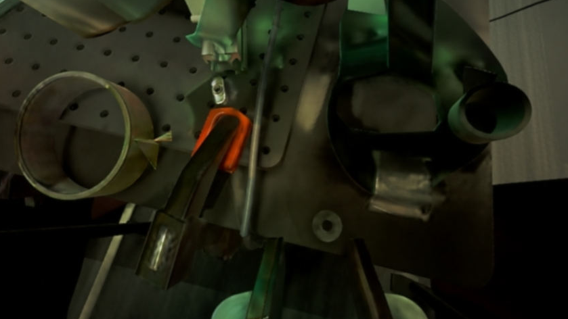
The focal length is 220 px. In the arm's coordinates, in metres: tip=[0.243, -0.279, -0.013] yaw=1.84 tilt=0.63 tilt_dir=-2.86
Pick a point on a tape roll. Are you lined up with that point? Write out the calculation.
Tape roll: at (35, 140)
Going straight down, the gripper lands at: (315, 238)
Error right in the picture ≈ -0.192 m
Error up in the picture ≈ 0.064 m
Picture right, in the arm's axes = (cos(yaw), sin(yaw)) = (cos(1.84), sin(1.84)) = (-0.266, 0.964)
Picture up, in the arm's axes = (-sin(yaw), cos(yaw)) = (-0.964, -0.266)
Move = error right × picture right + error up × picture up = -0.192 × (-0.266, 0.964) + 0.064 × (-0.964, -0.266) = (-0.011, -0.202) m
Goal = tip + move = (0.243, -0.279) + (-0.011, -0.202) = (0.232, -0.481) m
Distance to move = √((-0.011)² + (-0.202)²) = 0.202 m
Lined up (within 0.02 m)? 0.202 ≥ 0.02, so no
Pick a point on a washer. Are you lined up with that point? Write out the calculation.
Washer: at (332, 236)
Going straight down, the gripper lands at: (315, 238)
Error right in the picture ≈ 0.011 m
Error up in the picture ≈ 0.002 m
Picture right, in the arm's axes = (cos(yaw), sin(yaw)) = (cos(1.84), sin(1.84)) = (-0.266, 0.964)
Picture up, in the arm's axes = (-sin(yaw), cos(yaw)) = (-0.964, -0.266)
Move = error right × picture right + error up × picture up = 0.011 × (-0.266, 0.964) + 0.002 × (-0.964, -0.266) = (-0.005, 0.010) m
Goal = tip + move = (0.243, -0.279) + (-0.005, 0.010) = (0.238, -0.269) m
Distance to move = √((-0.005)² + 0.010²) = 0.011 m
Lined up (within 0.02 m)? 0.011 < 0.02, so yes
